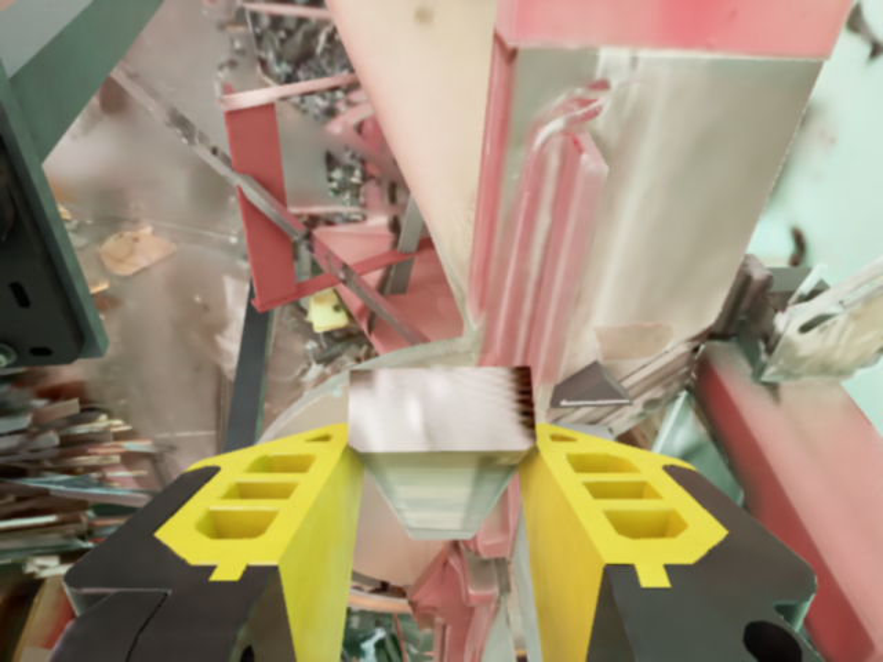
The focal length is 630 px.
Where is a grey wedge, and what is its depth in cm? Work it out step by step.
Pixel: (603, 393)
Edges: (589, 364), (591, 406)
Size in pixels = √((591 - 589)² + (406 - 364)²) = 42 px
Real size ≈ 2.7 cm
Depth = focal length · real size / size in pixels = 630 · 2.7 / 42 = 40.5 cm
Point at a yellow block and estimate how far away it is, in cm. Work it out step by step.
Pixel: (323, 305)
Edges: (323, 295), (329, 329)
Size in pixels = √((329 - 323)² + (329 - 295)²) = 35 px
Real size ≈ 7.7 cm
Depth = focal length · real size / size in pixels = 630 · 7.7 / 35 = 138.6 cm
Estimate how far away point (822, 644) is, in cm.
30.9
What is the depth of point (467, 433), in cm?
11.9
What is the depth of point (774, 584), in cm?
7.6
